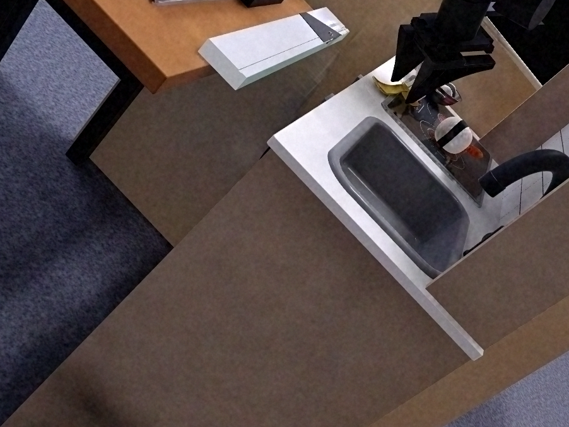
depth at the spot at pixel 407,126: 89.7 cm
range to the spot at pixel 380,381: 65.9 cm
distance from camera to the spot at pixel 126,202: 146.5 cm
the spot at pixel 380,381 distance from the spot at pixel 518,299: 15.8 cm
